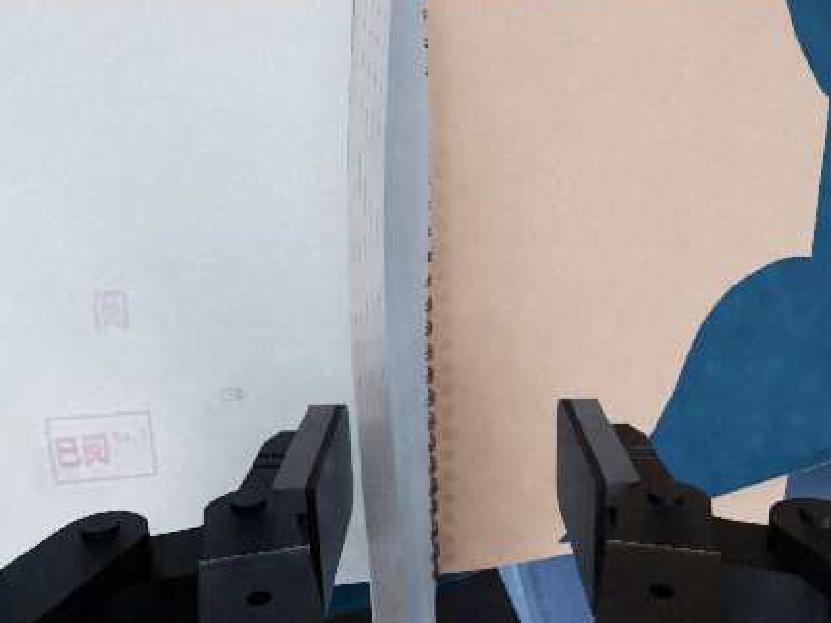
the surface at (428,263) distance from fingertips (millimeters): 140
